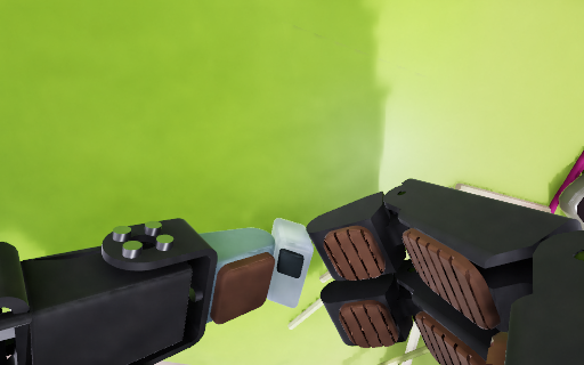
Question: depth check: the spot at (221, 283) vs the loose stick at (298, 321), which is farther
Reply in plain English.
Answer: Of the spot at (221, 283) and the loose stick at (298, 321), the more remote from the camera is the loose stick at (298, 321).

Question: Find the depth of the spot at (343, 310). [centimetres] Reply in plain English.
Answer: From where the picture was taken, the spot at (343, 310) is about 9.8 centimeters away.

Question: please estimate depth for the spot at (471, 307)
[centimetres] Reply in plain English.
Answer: The camera is separated from the spot at (471, 307) by 6.2 centimeters.

